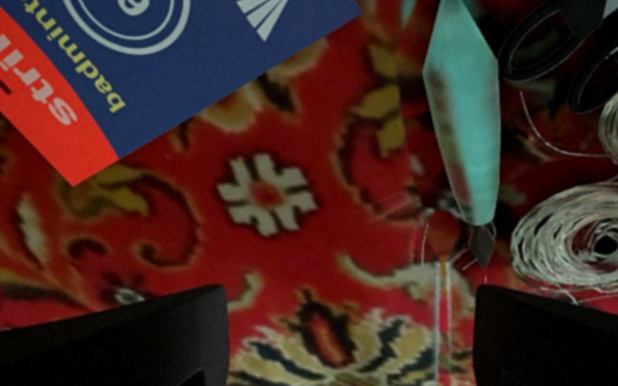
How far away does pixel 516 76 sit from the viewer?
21.5 cm

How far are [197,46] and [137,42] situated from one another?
2.7 cm

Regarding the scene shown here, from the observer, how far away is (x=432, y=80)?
0.679ft

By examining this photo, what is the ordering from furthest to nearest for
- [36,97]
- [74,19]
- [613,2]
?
[36,97] → [74,19] → [613,2]

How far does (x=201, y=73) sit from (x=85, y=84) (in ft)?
0.19

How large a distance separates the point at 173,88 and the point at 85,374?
0.22 metres

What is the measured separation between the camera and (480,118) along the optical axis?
20.9 cm

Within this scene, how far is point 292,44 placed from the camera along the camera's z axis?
9.29 inches

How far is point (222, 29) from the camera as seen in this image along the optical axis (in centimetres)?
23.6

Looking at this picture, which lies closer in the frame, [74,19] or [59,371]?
[59,371]

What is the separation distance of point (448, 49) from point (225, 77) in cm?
10.1

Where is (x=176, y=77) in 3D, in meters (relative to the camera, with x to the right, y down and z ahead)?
(-0.058, -0.051, 0.254)

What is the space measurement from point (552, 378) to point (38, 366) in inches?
1.85

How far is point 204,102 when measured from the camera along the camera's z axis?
0.852ft

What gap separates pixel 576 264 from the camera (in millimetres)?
245

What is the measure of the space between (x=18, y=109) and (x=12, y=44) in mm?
33

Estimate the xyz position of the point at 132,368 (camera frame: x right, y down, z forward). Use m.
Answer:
(-0.017, 0.017, 0.056)

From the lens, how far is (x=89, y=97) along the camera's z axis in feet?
0.89

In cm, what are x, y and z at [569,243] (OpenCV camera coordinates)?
(11.2, 2.2, 23.8)

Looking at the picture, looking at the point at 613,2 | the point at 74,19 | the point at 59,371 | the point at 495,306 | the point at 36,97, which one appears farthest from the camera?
the point at 36,97

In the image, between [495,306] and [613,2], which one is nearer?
[495,306]

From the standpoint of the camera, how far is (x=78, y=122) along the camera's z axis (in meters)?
0.28
